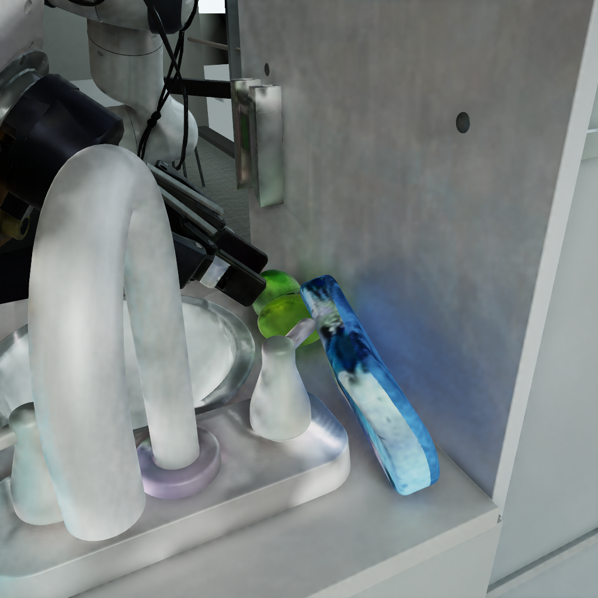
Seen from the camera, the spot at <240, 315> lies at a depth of 39.5 cm.
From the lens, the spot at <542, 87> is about 18.2 cm away.
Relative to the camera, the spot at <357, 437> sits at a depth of 28.6 cm.
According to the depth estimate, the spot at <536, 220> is 19.5 cm from the camera.
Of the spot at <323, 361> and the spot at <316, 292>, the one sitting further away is the spot at <323, 361>.
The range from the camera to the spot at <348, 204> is 30.9 cm.
